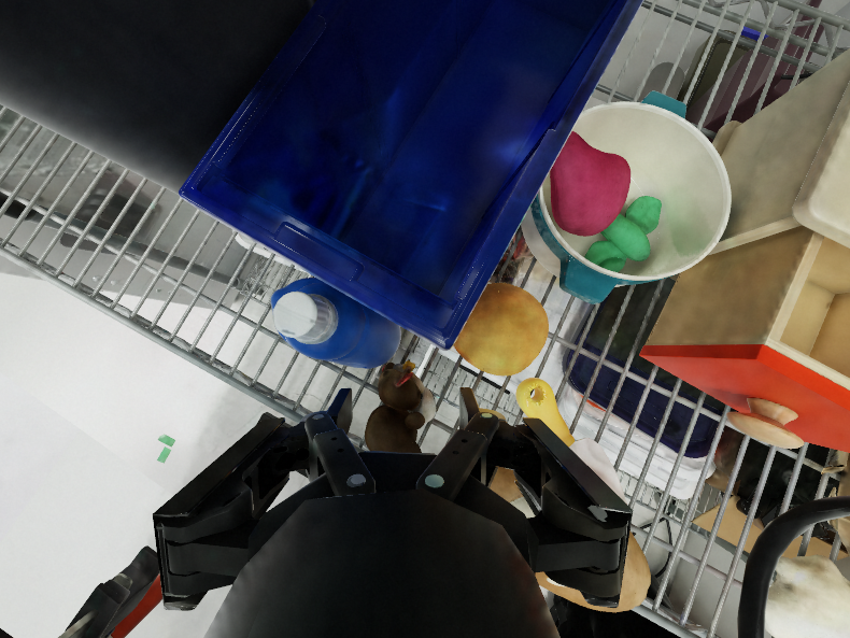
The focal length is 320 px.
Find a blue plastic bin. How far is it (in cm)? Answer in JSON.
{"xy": [457, 144], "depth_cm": 27.9}
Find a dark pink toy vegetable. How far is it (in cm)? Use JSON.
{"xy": [583, 203], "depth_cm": 22.0}
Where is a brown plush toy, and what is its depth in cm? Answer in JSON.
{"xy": [381, 430], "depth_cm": 21.0}
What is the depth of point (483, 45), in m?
0.29
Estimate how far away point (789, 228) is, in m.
0.18
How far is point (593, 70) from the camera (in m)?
0.14
